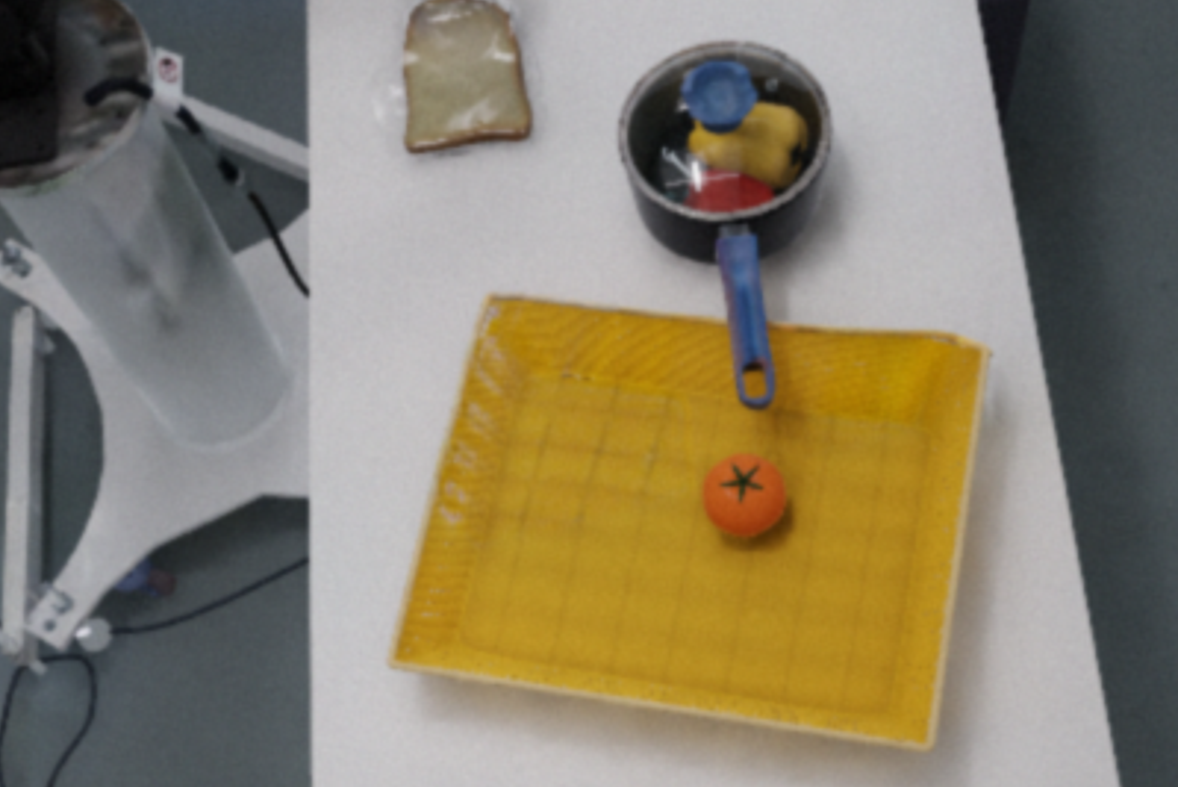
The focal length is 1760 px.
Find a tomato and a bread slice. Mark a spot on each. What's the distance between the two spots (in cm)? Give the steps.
Tomato: at (752, 478), depth ≈ 134.4 cm
Bread slice: at (490, 63), depth ≈ 156.6 cm
Offset in the image plane ≈ 43.3 cm
Depth offset = 156.6 - 134.4 = 22.2 cm
Straight-line distance = sqrt(offset in the image plane^2 + depth offset^2) = sqrt(43.3^2 + 22.2^2) = 48.7 cm
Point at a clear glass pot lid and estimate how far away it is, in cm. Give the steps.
Position in the image: (717, 134)
Edges: (618, 131), (829, 131)
Span in the image = 829 - 618 = 211 px
Physical span ≈ 17.0 cm
Depth = focal length * physical span / span in the image = 1760 * 17.0 / 211 = 141.8 cm
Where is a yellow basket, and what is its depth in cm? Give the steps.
Position in the image: (537, 585)
Edges: (436, 465), (962, 546)
Span in the image = sqrt((962 - 436)^2 + (546 - 465)^2) = 532 px
Physical span ≈ 40.9 cm
Depth = focal length * physical span / span in the image = 1760 * 40.9 / 532 = 135.3 cm
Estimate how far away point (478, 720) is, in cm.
136.8
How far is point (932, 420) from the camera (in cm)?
138.8
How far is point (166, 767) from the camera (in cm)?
219.3
